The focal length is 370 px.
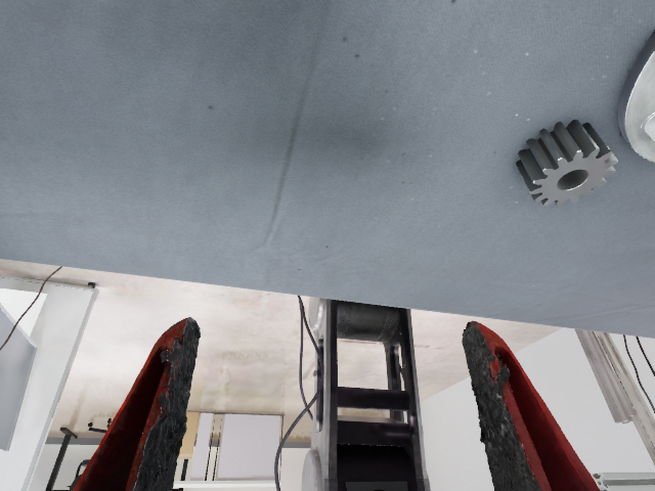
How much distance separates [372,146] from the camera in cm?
20.9

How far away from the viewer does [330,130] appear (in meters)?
0.199

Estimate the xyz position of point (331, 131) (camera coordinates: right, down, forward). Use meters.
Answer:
(0.002, -0.062, 0.200)

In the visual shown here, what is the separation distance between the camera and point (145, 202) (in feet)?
0.786

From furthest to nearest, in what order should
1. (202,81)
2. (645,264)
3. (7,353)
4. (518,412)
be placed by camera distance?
(7,353)
(645,264)
(202,81)
(518,412)

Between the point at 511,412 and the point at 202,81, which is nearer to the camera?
the point at 511,412

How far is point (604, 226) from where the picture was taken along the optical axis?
274 millimetres

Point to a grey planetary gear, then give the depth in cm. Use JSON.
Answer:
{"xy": [561, 153], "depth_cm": 19.0}

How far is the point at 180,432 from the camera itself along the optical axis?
0.307 feet

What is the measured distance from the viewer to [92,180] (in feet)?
0.733

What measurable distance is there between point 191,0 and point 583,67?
0.180 metres

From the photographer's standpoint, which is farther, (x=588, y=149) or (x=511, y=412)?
(x=588, y=149)

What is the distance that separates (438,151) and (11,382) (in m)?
1.931

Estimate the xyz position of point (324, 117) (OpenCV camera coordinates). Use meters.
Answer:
(-0.001, -0.068, 0.193)

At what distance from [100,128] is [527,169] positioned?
0.234 m

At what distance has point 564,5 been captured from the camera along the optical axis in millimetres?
153

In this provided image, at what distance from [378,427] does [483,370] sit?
0.552 meters

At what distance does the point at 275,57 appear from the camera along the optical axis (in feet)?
0.549
